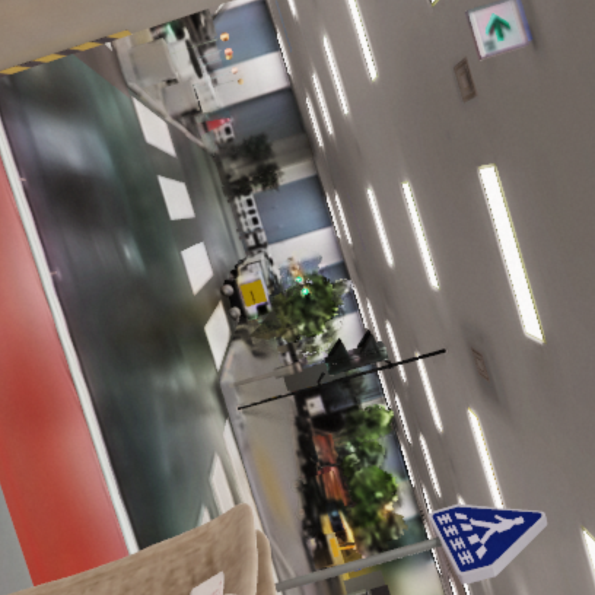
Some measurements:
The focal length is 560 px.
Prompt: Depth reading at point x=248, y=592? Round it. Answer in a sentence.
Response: Point x=248, y=592 lies at roughly 17 centimeters from the camera.

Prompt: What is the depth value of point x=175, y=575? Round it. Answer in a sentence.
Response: Measured from the camera, point x=175, y=575 is 20 centimeters away.

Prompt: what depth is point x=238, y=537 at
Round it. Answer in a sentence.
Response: Measured from the camera, point x=238, y=537 is 20 centimeters away.

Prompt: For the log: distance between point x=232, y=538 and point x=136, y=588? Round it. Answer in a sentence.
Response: The direct distance between point x=232, y=538 and point x=136, y=588 works out to 4 centimeters.

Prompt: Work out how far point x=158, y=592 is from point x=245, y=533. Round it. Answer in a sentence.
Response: The direct distance between point x=158, y=592 and point x=245, y=533 works out to 4 centimeters.

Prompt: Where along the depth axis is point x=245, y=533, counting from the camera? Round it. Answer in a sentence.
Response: From the viewpoint of this photo, point x=245, y=533 is 20 centimeters away.

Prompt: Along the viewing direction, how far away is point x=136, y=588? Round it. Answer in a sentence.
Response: Along the camera's viewing axis, point x=136, y=588 is 20 centimeters out.

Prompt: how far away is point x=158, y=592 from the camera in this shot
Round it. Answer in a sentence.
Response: The range from the camera to point x=158, y=592 is 20 centimeters.

